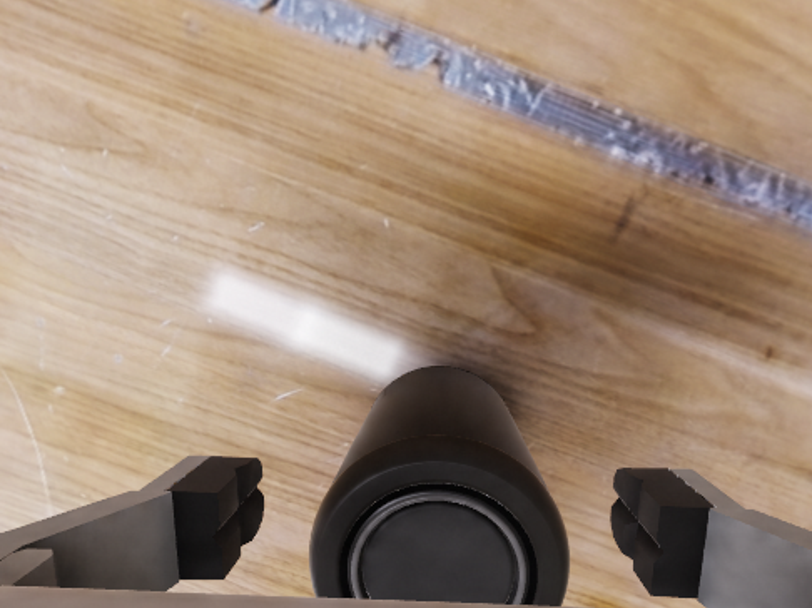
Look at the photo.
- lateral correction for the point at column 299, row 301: left
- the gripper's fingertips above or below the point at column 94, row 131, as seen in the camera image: below
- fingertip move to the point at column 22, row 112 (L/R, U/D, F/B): 208mm left, 129mm up, 120mm forward
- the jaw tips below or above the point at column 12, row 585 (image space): above
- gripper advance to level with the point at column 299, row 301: 120mm
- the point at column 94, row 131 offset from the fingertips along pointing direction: 120mm
